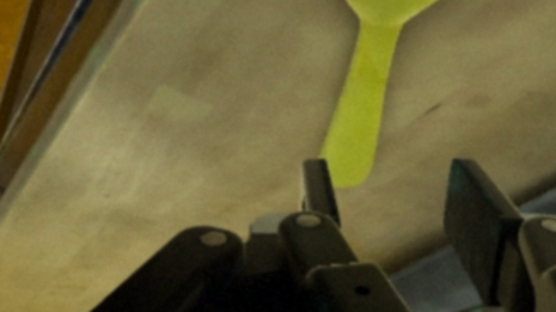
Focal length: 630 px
From where the picture was taken, point 164,222 is about 32.2 centimeters away.
Of point 186,63 and point 285,150, the camera is closer to point 186,63.
Comparing how far point 169,174 and point 200,288 are from the camera, the nearer is point 200,288.
The camera sees point 521,79 at a depth of 22.6 centimeters.
